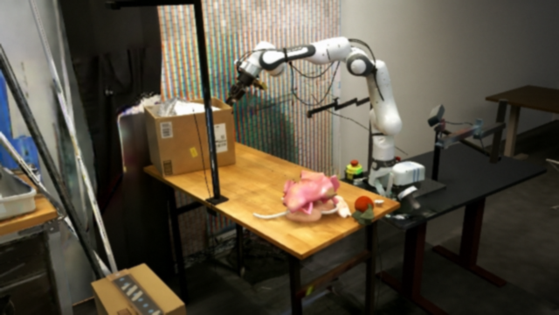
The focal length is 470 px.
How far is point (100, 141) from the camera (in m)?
2.515
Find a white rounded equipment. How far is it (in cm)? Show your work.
Pixel: (413, 172)
Edge pixels: (375, 187), (425, 170)
Size in pixels = sqrt((425 - 375)^2 + (187 - 170)^2) = 53 px
Actual size ≈ 26.0 cm
Depth = focal length * actual size / size in pixels = 470 * 26.0 / 53 = 230.6 cm
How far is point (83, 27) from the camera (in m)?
2.329
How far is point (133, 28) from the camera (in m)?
2.513
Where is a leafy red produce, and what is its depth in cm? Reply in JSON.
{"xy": [368, 214], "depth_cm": 185.1}
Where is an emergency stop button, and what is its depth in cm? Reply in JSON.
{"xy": [354, 167], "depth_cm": 258.3}
